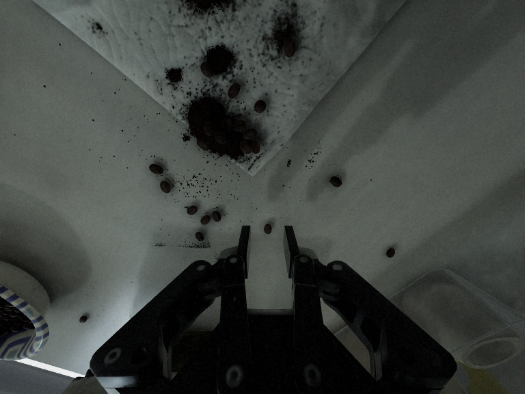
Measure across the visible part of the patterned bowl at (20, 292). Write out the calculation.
True span ≈ 9.7 cm
Opposite edges: (24, 271), (24, 358)
Apparent span = 358 - 271 = 87 px
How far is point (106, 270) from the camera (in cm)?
20.1
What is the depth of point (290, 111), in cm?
13.6
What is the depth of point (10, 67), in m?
0.126
